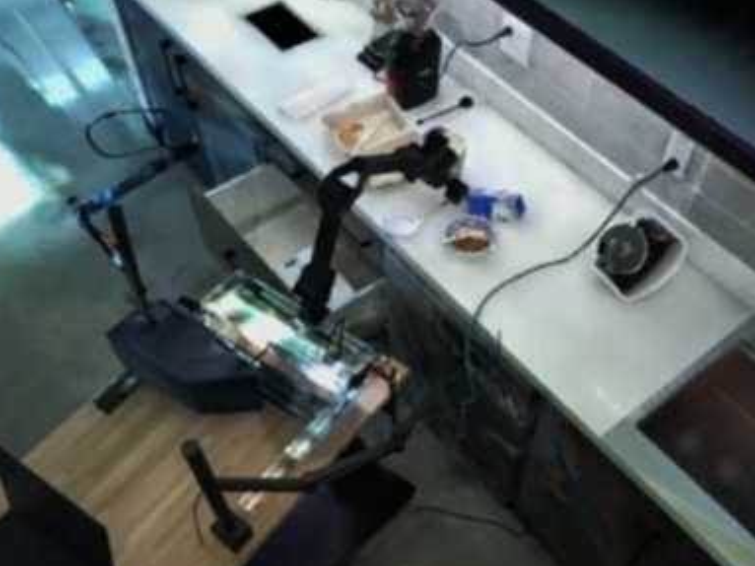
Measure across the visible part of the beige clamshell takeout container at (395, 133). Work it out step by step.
Real span ≈ 23.8 cm
Edge pixels: (331, 136), (407, 117)
Span in the image = √((407 - 331)² + (136 - 117)²) = 78 px
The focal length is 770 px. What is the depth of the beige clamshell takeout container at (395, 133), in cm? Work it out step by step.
Depth = focal length × real span / span in the image = 770 × 23.8 / 78 = 234.9 cm
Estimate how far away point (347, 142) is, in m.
2.291
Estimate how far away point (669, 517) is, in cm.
178.4
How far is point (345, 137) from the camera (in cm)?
229.8
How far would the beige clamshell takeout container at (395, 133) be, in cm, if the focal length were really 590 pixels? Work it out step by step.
Depth = focal length × real span / span in the image = 590 × 23.8 / 78 = 180.0 cm
